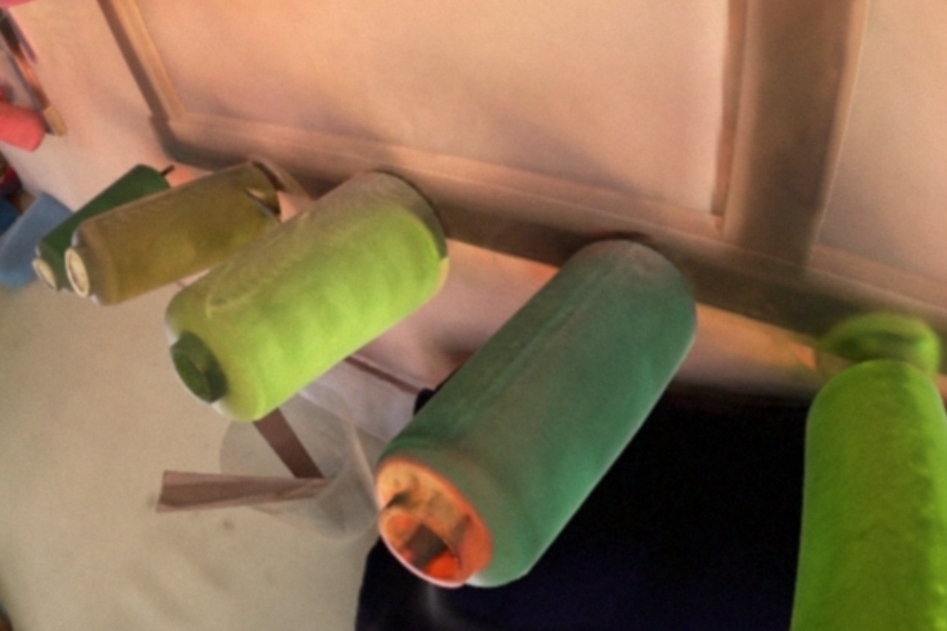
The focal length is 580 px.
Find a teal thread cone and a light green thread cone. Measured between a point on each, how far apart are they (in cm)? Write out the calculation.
Teal thread cone: at (561, 371), depth ≈ 14.0 cm
Light green thread cone: at (287, 334), depth ≈ 19.0 cm
Offset across the image ≈ 8.3 cm
Depth offset = 19.0 - 14.0 = 5.0 cm
Total distance = √(offset across the image² + depth offset²) = √(8.3² + 5.0²) = 9.7 cm
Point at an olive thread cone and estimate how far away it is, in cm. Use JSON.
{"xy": [181, 234], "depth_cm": 26.1}
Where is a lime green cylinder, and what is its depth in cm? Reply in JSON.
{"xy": [901, 579], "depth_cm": 7.8}
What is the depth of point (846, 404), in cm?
14.2
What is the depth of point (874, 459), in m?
0.11
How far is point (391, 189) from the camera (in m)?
0.25
